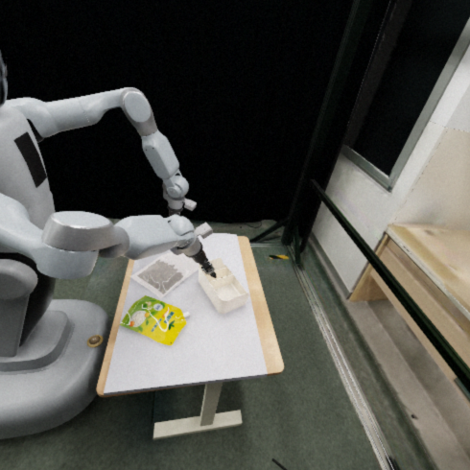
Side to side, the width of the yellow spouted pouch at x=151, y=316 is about 14 centimetres.
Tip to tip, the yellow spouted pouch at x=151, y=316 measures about 20 centimetres.
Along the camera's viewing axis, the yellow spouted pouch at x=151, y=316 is 96 centimetres out.
